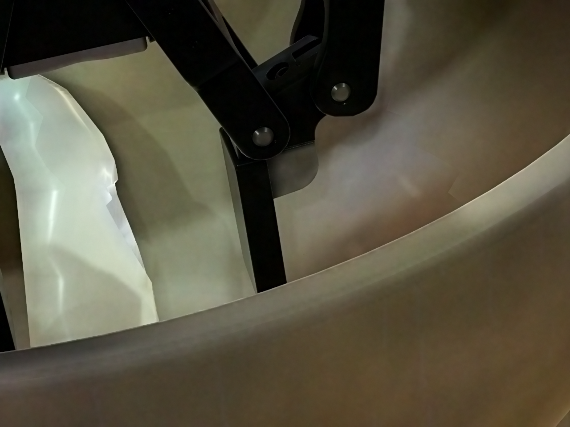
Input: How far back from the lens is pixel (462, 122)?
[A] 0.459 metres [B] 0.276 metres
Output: A
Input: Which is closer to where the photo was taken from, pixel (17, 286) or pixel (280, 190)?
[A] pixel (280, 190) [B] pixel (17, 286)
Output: A
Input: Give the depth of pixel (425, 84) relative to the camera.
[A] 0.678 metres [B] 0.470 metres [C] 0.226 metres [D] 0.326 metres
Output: B
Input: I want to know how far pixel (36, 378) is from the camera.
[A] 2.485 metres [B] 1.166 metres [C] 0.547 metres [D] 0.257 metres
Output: D
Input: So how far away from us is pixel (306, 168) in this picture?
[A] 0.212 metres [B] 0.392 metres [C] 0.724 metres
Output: B
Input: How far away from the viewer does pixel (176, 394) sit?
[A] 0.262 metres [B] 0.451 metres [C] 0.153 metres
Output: A
